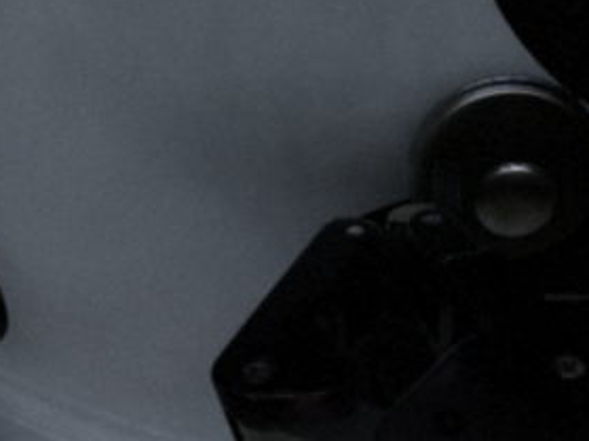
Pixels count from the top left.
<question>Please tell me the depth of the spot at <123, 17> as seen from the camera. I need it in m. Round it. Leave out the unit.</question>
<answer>0.18</answer>
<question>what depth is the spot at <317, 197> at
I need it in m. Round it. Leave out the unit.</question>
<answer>0.21</answer>
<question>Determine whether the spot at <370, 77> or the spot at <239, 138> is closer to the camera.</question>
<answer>spot at <370, 77></answer>
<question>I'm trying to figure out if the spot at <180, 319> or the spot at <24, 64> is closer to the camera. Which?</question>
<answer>spot at <24, 64></answer>
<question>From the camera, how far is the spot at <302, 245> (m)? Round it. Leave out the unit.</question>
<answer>0.23</answer>
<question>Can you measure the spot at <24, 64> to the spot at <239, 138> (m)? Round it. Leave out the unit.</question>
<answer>0.11</answer>
